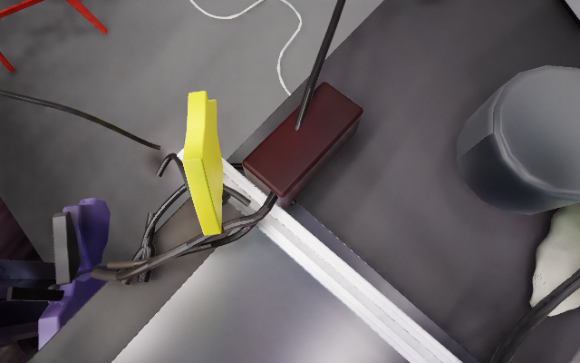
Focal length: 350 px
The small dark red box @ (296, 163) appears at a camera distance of 288 millimeters.
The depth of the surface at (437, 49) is 367 millimeters.
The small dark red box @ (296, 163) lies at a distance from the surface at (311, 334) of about 143 millimeters.
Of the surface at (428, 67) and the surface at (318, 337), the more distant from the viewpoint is the surface at (428, 67).
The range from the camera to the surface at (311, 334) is 296 millimeters.
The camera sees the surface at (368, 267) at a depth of 306 millimeters.
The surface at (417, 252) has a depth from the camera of 318 millimeters.
